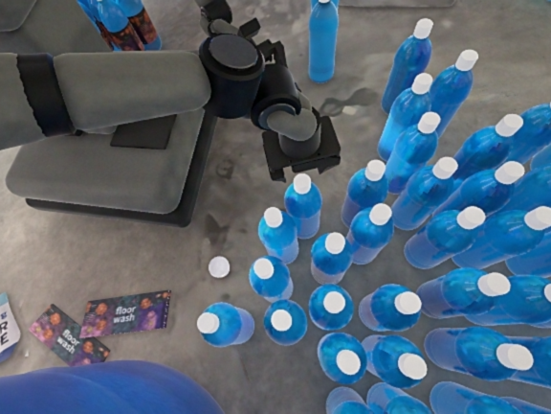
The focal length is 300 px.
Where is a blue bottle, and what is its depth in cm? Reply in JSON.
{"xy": [324, 40], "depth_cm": 81.2}
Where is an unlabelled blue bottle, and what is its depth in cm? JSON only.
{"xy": [240, 332], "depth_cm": 55.6}
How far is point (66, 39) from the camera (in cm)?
56.3
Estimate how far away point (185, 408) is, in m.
0.489
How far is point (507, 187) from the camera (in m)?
0.514
